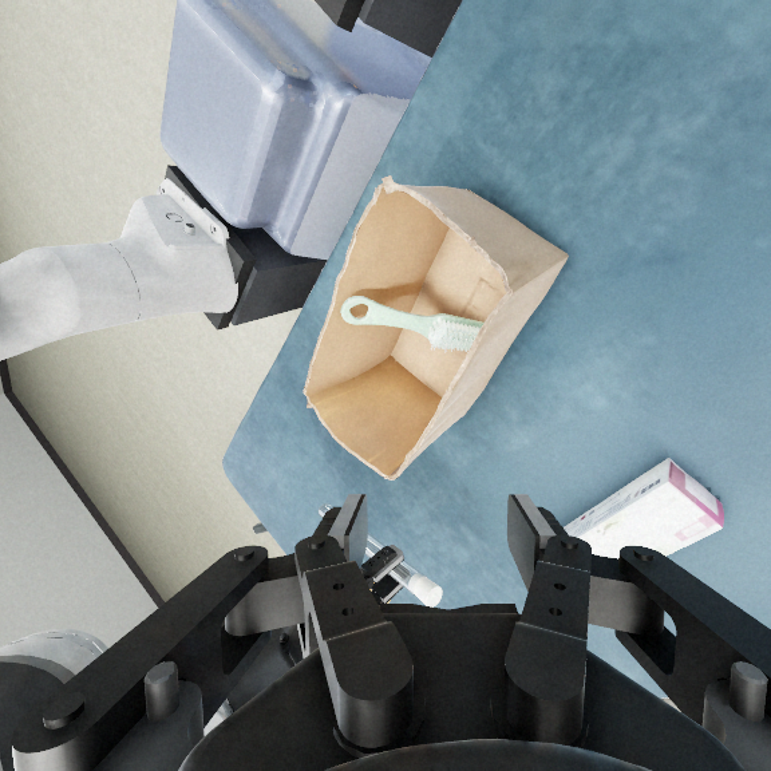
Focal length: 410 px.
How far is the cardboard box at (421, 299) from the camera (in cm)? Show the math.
Actual size ≈ 27.2 cm
Edges: (332, 436), (487, 200)
Size in the image = sqrt((487 - 332)^2 + (436 - 200)^2) = 282 px
Distance from the camera = focal length * actual size / size in the image = 410 * 27.2 / 282 = 39.5 cm
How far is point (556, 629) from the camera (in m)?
0.076
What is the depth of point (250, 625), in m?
0.108
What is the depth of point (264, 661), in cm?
31.3
